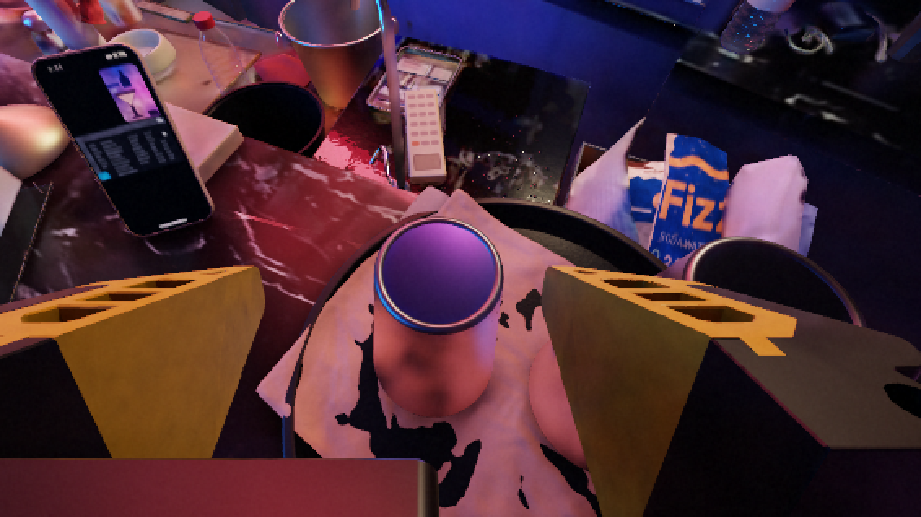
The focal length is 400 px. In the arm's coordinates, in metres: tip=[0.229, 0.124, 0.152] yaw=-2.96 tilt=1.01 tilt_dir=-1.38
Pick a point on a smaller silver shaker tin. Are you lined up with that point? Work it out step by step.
Smaller silver shaker tin: pixel (456, 322)
Spot straight below the gripper: (412, 377)
Gap right in the picture ≈ 0.020 m
Gap up in the picture ≈ 0.009 m
Picture right, in the arm's axes = (cos(yaw), sin(yaw)) = (cos(-2.96), sin(-2.96)) = (-0.984, -0.181)
Picture up, in the arm's axes = (-sin(yaw), cos(yaw)) = (0.181, -0.984)
Move = gap right × picture right + gap up × picture up = 0.020 × (-0.984, -0.181) + 0.009 × (0.181, -0.984) = (-0.018, -0.012) m
Target = tip + move = (0.229, 0.124) + (-0.018, -0.012) = (0.211, 0.112) m
Length of the move = √((-0.018)² + (-0.012)²) = 0.022 m
Lined up (within 0.02 m)? 0.022 ≥ 0.02, so no
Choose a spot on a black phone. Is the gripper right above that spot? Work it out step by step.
Black phone: pixel (121, 83)
Spot straight below the gripper: (412, 377)
Gap right in the picture ≈ -0.225 m
Gap up in the picture ≈ 0.209 m
Picture right, in the arm's axes = (cos(yaw), sin(yaw)) = (cos(-2.96), sin(-2.96)) = (-0.984, -0.181)
Picture up, in the arm's axes = (-sin(yaw), cos(yaw)) = (0.181, -0.984)
Move = gap right × picture right + gap up × picture up = -0.225 × (-0.984, -0.181) + 0.209 × (0.181, -0.984) = (0.259, -0.165) m
Target = tip + move = (0.229, 0.124) + (0.259, -0.165) = (0.488, -0.041) m
Length of the move = √(0.259² + (-0.165)²) = 0.307 m
Lined up (within 0.02 m)? 0.307 ≥ 0.02, so no
